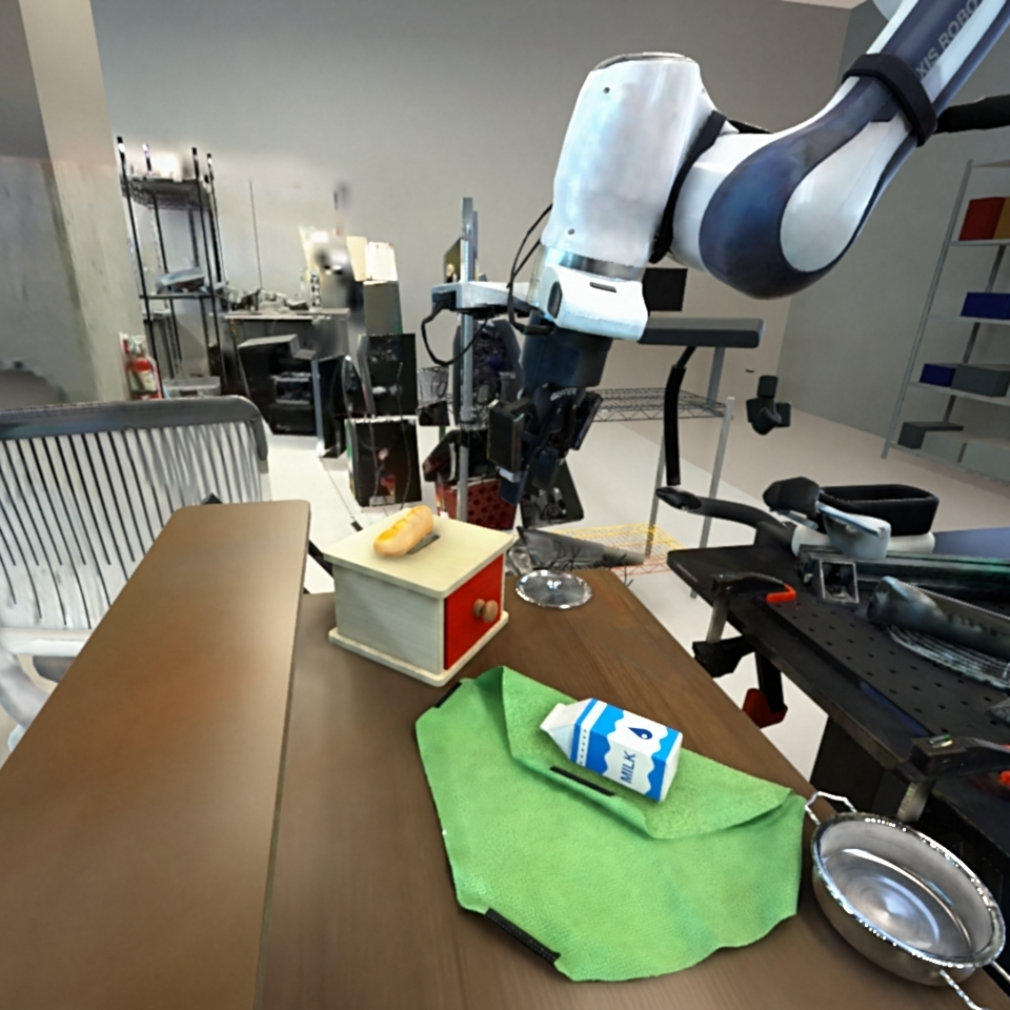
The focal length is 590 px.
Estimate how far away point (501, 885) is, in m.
0.39
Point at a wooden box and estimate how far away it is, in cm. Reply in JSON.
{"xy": [418, 637], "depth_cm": 58.0}
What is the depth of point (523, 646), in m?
0.65
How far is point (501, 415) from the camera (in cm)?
49.2
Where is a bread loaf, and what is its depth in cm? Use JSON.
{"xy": [384, 544], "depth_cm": 58.8}
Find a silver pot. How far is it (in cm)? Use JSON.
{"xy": [943, 915], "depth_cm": 37.9}
